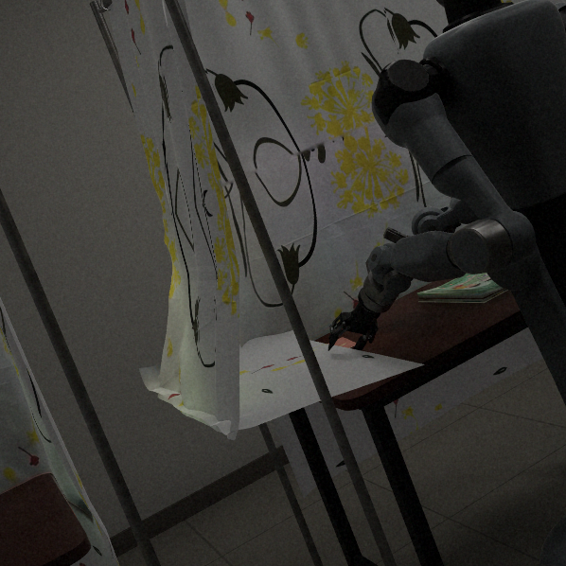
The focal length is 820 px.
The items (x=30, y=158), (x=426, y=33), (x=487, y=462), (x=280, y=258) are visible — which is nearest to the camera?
(x=280, y=258)

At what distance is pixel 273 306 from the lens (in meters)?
2.234

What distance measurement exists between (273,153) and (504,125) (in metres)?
0.827

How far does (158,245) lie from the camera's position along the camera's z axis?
3.385 metres

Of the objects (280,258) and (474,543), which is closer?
(280,258)

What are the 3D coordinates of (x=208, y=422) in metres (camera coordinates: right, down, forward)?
(-0.145, 0.273, 1.620)

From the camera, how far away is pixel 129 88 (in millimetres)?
2046

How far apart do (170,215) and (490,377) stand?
1157 millimetres

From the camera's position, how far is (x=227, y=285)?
1.588 metres

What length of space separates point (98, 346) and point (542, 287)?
210.3 centimetres

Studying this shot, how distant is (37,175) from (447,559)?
204.2 centimetres

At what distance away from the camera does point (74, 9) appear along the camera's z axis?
3.252m

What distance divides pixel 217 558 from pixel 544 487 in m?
1.166

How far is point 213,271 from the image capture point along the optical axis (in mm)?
1688

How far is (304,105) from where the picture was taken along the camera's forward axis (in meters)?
2.278

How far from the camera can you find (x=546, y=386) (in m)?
3.338

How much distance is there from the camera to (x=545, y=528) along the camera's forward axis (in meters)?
2.365

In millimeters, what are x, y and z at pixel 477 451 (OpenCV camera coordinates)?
(705, 608, 3010)

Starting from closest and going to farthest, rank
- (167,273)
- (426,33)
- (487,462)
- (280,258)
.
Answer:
1. (280,258)
2. (426,33)
3. (487,462)
4. (167,273)

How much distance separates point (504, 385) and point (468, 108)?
7.169 ft

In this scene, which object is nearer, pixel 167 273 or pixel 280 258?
pixel 280 258

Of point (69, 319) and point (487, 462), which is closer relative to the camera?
point (487, 462)

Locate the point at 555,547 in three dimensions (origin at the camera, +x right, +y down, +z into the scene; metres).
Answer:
(0.581, 0.565, 1.782)
